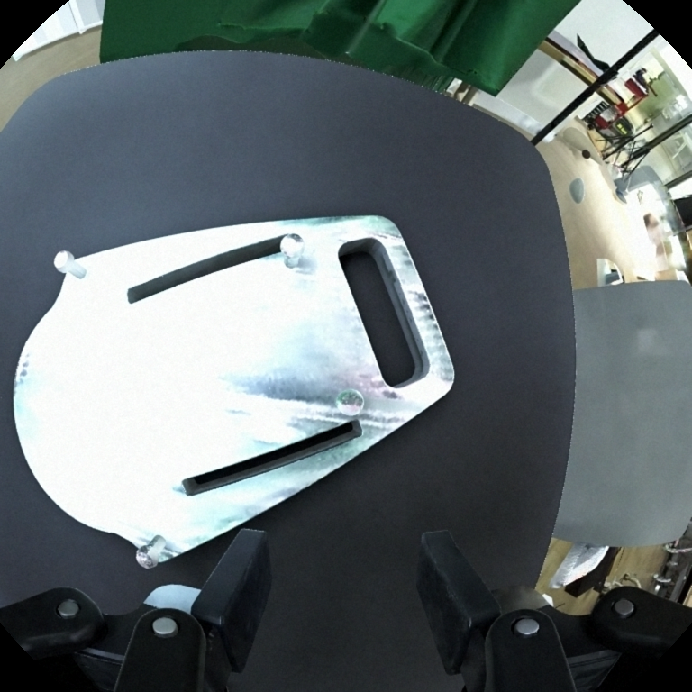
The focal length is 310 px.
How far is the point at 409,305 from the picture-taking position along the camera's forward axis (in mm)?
172

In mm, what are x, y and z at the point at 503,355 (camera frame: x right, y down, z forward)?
(117, 7, 206)

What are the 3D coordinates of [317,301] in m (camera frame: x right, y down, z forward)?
(-0.015, -0.024, 0.160)

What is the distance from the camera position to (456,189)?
0.723ft

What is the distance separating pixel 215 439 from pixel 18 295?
203 millimetres

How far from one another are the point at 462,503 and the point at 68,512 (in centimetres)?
26.0

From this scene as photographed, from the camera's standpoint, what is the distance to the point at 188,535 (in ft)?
0.418

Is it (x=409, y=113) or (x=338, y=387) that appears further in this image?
(x=409, y=113)

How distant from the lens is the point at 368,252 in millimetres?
192

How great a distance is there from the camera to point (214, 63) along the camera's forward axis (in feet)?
0.634

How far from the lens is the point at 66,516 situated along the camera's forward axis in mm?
123

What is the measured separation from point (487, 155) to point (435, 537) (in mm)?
317

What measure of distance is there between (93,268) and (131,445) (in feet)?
0.346

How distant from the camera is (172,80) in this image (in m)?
0.182

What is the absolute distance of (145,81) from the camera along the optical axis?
175 mm

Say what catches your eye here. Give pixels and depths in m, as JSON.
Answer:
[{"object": "flat board", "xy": [256, 390], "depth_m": 0.147}]

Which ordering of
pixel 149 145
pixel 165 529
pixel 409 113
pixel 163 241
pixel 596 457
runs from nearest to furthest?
1. pixel 165 529
2. pixel 163 241
3. pixel 149 145
4. pixel 409 113
5. pixel 596 457

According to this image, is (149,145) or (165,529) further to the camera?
(149,145)
